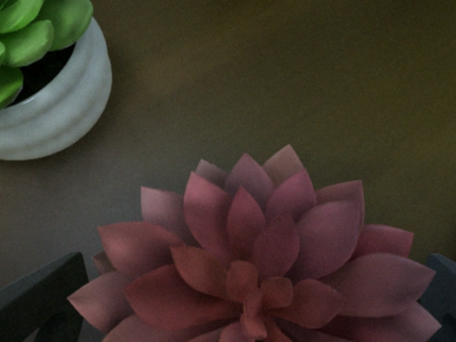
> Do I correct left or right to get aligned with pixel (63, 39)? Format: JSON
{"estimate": "left"}
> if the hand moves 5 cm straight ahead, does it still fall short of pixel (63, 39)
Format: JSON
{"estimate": false}
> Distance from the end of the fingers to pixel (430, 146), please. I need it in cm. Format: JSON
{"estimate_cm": 8.6}
